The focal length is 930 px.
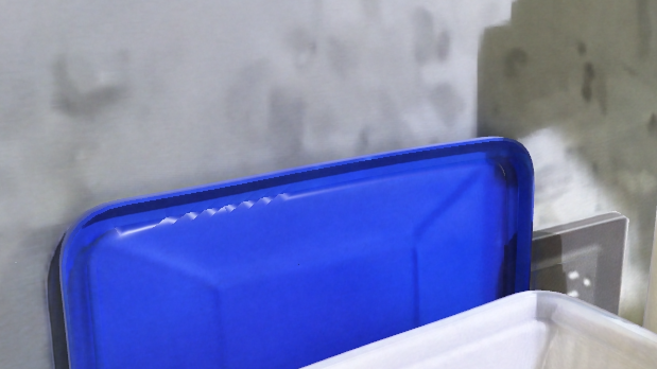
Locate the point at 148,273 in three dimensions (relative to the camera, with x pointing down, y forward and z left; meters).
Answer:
(0.039, 0.412, 0.080)

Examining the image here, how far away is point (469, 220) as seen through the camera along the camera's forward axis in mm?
506

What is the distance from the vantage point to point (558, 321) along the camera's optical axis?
19.78 inches

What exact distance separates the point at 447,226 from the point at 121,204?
186 mm

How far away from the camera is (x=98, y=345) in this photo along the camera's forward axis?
0.410 metres

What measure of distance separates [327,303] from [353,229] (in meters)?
0.041

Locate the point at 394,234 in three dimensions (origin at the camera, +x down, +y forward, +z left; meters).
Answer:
(0.026, 0.481, -0.034)

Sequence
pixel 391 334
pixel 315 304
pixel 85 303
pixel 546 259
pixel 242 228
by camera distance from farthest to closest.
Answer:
1. pixel 546 259
2. pixel 391 334
3. pixel 315 304
4. pixel 242 228
5. pixel 85 303

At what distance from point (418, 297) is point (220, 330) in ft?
0.389

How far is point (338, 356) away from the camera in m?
0.439

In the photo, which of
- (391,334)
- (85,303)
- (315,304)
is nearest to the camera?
(85,303)

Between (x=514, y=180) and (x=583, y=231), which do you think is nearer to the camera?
(x=514, y=180)

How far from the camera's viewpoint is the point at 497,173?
0.508 metres

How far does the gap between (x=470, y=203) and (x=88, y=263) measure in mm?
210

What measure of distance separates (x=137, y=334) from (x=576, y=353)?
0.764 feet

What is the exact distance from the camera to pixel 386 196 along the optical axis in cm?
47.3

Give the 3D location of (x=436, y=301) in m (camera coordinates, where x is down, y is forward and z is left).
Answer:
(0.065, 0.510, -0.060)

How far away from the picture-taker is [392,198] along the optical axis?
475mm

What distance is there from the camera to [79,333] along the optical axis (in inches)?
15.95

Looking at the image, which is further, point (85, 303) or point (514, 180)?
point (514, 180)

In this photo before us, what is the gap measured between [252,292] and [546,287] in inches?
7.97

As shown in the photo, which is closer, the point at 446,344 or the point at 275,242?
the point at 275,242

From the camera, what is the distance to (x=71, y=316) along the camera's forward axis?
0.401m
